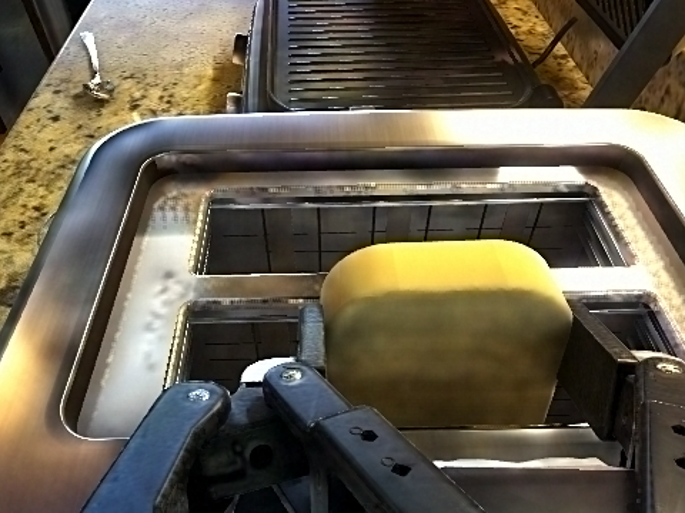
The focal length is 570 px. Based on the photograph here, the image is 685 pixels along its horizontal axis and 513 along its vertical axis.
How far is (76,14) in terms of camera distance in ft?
3.031

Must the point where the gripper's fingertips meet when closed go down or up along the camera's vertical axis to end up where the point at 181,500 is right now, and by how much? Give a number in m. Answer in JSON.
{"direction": "down", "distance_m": 0.020}

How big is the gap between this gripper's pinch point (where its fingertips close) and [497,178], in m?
0.082

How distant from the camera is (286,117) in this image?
23.6cm

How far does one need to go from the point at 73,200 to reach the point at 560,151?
0.185 metres

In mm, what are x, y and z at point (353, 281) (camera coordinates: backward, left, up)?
(-148, -3, -7)

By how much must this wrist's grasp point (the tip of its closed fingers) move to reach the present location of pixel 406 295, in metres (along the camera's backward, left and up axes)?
(0.029, 0.012, 0.010)

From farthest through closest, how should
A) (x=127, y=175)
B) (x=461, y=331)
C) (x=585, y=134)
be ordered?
(x=585, y=134) → (x=127, y=175) → (x=461, y=331)

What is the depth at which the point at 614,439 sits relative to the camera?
13.3 centimetres

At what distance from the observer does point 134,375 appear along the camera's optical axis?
0.162 meters

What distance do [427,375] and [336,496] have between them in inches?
2.66

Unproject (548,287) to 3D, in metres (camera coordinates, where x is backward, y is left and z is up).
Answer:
(-0.145, -0.052, -0.008)

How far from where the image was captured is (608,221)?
214mm

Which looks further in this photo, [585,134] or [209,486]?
[585,134]

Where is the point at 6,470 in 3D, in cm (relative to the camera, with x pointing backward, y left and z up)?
(-13.2, 7.9, -5.0)

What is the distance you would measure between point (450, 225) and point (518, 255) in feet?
0.309

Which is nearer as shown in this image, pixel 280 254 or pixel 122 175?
pixel 122 175

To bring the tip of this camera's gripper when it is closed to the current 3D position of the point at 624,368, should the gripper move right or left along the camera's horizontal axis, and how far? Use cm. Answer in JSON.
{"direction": "right", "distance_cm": 3.5}

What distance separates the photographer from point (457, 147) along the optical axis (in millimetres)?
223

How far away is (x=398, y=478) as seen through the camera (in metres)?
0.082

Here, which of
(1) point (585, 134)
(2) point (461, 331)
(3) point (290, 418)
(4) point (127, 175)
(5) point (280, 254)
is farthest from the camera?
(5) point (280, 254)

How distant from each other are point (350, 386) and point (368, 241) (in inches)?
3.96

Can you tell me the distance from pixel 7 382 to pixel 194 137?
11.6 centimetres

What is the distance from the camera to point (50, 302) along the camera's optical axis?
0.546 ft

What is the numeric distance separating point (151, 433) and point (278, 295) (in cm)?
8.7

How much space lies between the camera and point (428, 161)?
0.227 m
